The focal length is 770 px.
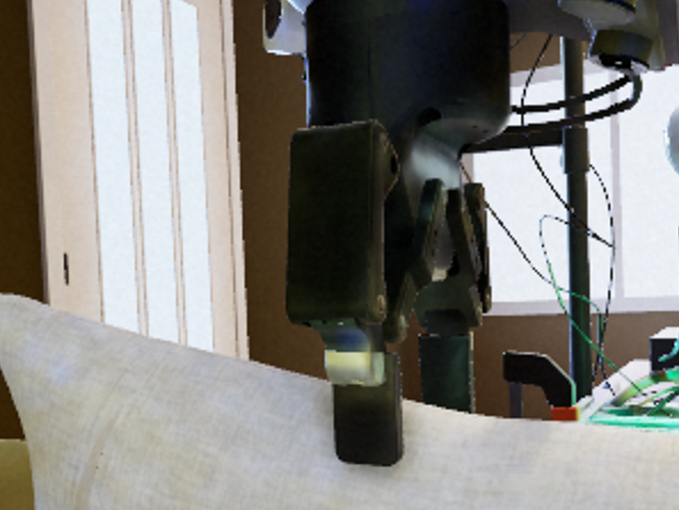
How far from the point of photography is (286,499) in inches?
10.09

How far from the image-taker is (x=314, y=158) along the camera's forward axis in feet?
0.761

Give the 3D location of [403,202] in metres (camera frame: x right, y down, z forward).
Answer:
(0.021, -0.017, 0.258)

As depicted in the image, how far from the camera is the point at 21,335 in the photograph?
1.071 ft

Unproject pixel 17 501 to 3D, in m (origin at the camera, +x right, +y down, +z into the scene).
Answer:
(-0.468, 0.358, 1.078)

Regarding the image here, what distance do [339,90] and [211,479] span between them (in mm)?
145

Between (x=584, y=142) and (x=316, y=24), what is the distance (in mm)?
1039

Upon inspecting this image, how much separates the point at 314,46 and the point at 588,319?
3.424 feet

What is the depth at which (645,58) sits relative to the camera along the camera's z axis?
28.8 cm

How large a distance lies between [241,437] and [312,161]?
0.346 feet

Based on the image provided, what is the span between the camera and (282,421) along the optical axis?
268 millimetres

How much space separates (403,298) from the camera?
242 millimetres

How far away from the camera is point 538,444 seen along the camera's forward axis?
0.769ft

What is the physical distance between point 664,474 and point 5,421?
199.3 cm

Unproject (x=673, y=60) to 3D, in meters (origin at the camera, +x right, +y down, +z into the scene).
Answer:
(0.134, -0.077, 0.318)

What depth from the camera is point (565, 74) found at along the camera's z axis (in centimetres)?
125.3

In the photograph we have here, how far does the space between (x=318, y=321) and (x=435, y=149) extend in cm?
9.4

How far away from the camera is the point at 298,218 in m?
0.231
